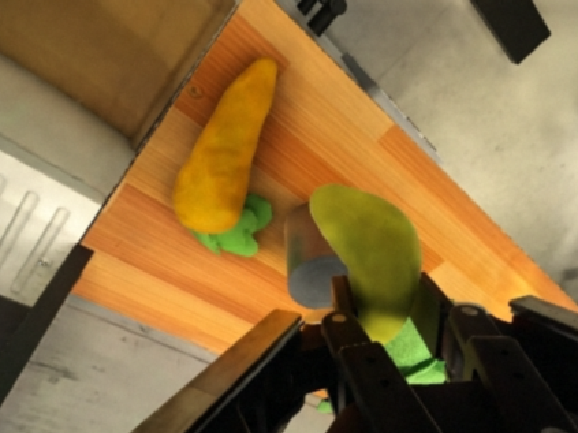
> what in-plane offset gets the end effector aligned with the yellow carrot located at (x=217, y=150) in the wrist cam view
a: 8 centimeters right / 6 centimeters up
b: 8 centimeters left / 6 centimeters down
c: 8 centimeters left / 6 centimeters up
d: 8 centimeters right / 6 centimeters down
c
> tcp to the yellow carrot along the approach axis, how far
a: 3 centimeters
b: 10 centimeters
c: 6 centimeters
c
